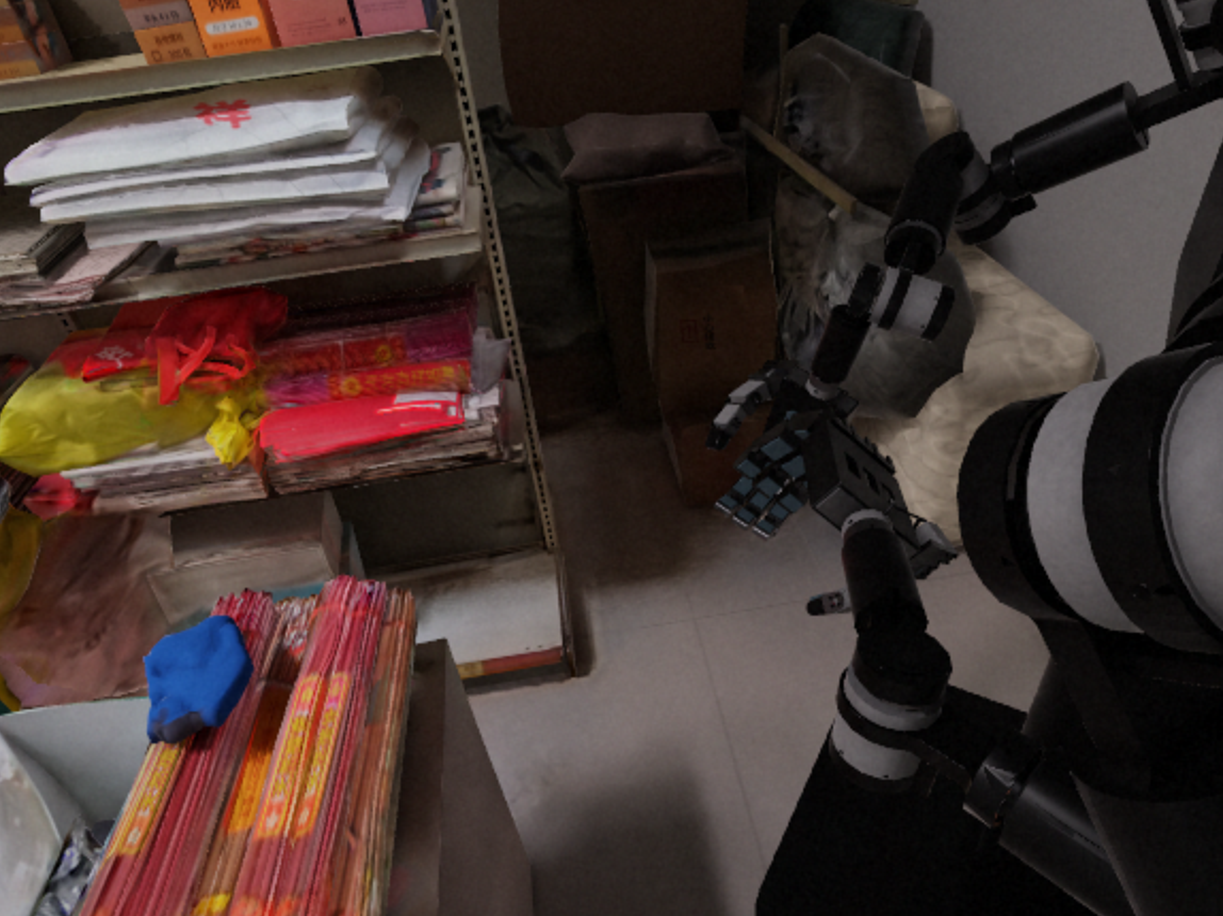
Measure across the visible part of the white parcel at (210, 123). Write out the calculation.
Actual size ≈ 51.2 cm
Edge pixels: (27, 148), (376, 101)
Size in pixels = √((376 − 27)² + (148 − 101)²) = 352 px
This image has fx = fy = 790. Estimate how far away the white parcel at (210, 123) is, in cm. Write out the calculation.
Distance from the camera = focal length × actual size / size in pixels = 790 × 51.2 / 352 = 114.9 cm
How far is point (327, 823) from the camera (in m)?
0.809
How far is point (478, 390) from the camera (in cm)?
156.9
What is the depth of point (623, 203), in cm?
227.3
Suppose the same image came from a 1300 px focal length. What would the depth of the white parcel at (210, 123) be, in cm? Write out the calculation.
Distance from the camera = focal length × actual size / size in pixels = 1300 × 51.2 / 352 = 189.1 cm
